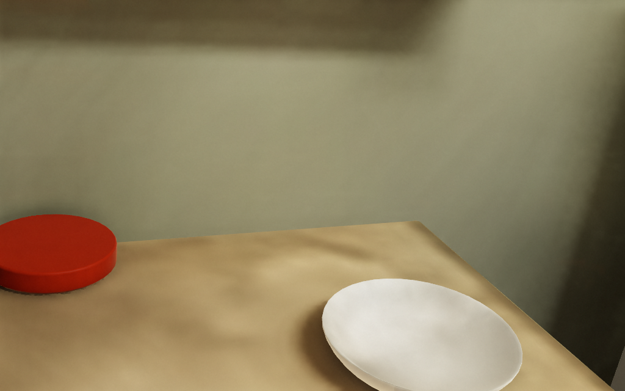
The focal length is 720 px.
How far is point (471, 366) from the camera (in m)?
0.371
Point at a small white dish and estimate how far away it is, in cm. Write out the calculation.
Position in the image: (406, 314)
Endpoints: (325, 334), (516, 334)
Size in the image = 516 - 325 = 191 px
True size: about 10.2 cm
Depth = focal length * true size / size in the image = 720 * 10.2 / 191 = 38.5 cm
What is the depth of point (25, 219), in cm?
43.7
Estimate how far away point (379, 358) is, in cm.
36.9
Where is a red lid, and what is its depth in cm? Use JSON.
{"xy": [65, 248], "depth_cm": 41.1}
